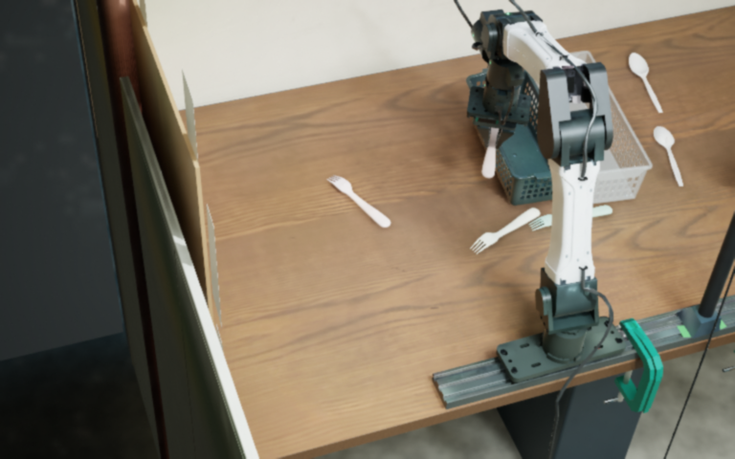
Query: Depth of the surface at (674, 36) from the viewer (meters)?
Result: about 2.53m
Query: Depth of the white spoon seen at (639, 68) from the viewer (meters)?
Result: about 2.44m
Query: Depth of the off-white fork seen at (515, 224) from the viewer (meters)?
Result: about 2.11m
